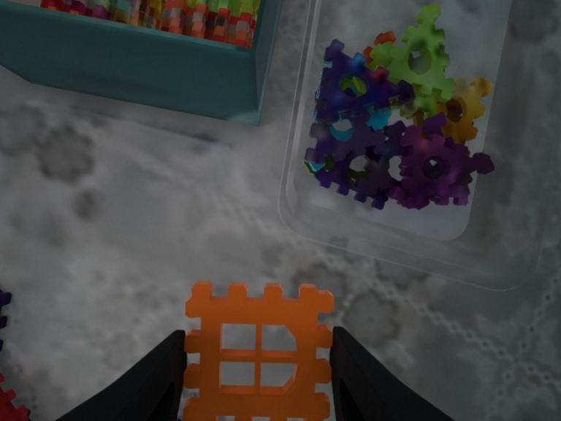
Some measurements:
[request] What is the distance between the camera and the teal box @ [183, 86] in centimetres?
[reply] 17.3 cm.
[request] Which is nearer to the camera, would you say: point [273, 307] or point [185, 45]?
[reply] Point [273, 307].
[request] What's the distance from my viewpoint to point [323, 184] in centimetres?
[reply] 20.6 cm.
